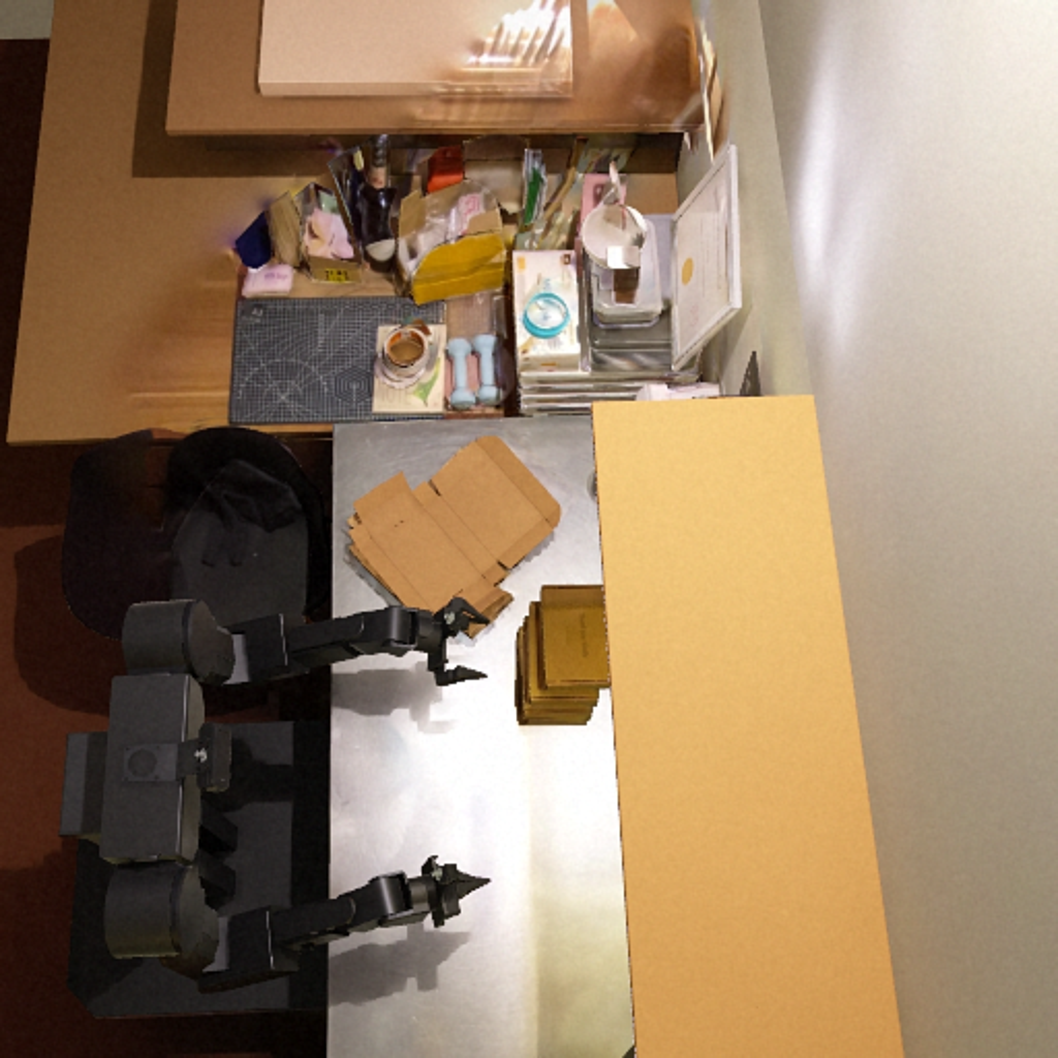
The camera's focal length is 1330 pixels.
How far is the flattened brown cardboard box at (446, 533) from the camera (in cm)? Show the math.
True size ≈ 35.2 cm
Endpoints: (386, 584), (526, 467)
Apparent size = √((526 - 386)² + (584 - 467)²) = 182 px
Depth = focal length × true size / apparent size = 1330 × 35.2 / 182 = 257.2 cm
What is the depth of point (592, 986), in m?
2.30
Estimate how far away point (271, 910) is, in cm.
215.2
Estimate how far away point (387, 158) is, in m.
2.73
